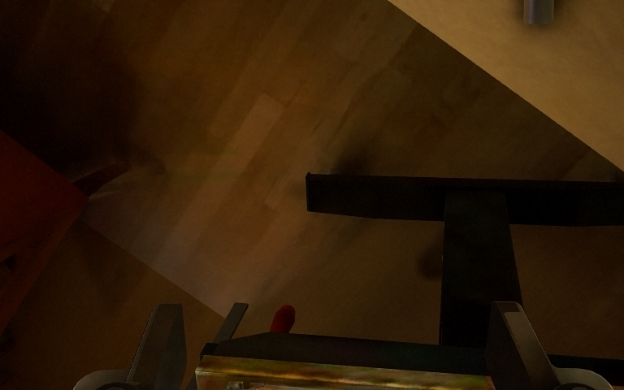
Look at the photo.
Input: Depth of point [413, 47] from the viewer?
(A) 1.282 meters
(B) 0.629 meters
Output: A
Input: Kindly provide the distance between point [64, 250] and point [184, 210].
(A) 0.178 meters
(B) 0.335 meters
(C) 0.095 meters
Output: B
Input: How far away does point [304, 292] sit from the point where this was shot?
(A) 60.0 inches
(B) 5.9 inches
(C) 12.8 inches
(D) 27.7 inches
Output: A
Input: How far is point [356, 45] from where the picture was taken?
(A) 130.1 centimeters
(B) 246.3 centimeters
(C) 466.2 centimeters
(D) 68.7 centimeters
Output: A
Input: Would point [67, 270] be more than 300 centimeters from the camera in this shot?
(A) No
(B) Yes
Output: A
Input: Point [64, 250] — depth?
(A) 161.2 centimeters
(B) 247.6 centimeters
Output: A
